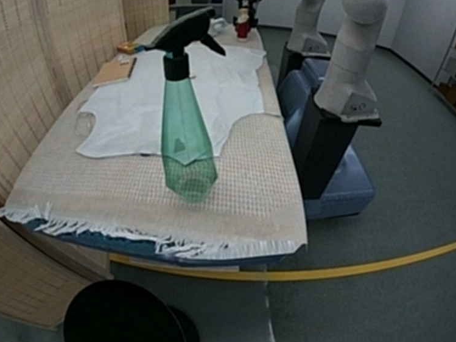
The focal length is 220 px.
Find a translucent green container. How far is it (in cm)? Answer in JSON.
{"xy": [196, 184], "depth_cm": 33.9}
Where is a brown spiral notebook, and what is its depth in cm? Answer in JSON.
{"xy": [108, 75], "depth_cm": 69.3}
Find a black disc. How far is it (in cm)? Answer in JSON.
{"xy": [112, 338], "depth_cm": 34.2}
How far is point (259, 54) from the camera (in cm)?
92.9
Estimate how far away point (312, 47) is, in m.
0.96
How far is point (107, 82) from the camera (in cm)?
65.9
